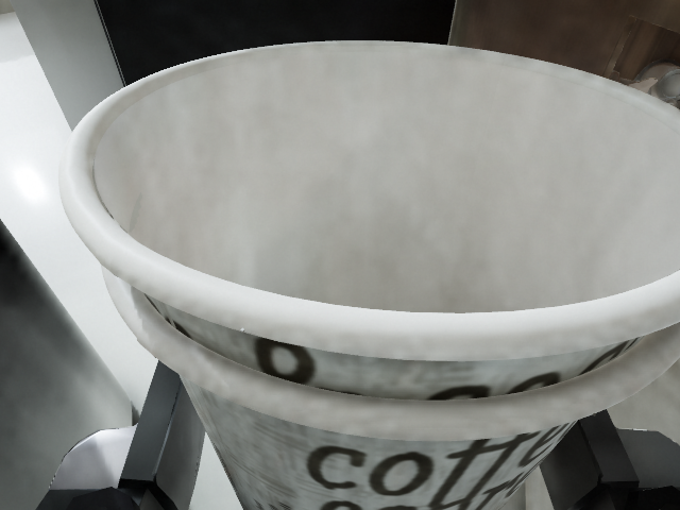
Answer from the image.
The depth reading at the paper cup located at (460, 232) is 111 millimeters.
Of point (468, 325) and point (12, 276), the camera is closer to point (468, 325).
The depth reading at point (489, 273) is 108 millimeters.
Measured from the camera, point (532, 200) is 93 millimeters away.
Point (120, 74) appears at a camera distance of 171 millimeters.
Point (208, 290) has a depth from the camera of 33 millimeters.
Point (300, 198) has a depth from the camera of 111 millimeters.
